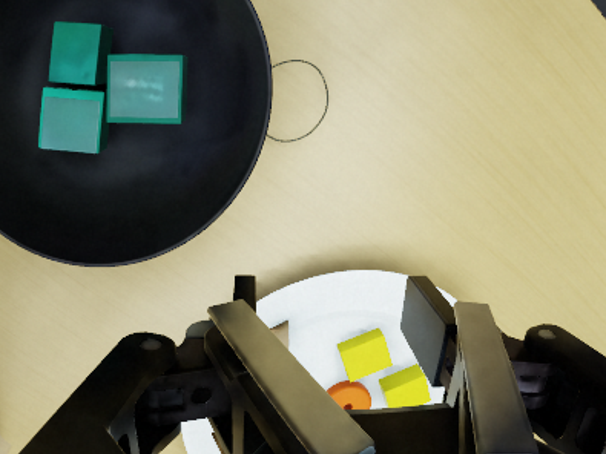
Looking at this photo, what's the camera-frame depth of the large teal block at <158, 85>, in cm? 24.2 cm
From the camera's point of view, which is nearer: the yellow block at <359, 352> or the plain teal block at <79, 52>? the plain teal block
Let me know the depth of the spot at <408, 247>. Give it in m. 0.331 m
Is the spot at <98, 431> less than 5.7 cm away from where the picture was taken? no
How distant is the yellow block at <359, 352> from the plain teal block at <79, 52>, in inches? 9.9 in
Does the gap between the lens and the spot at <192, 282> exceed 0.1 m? yes
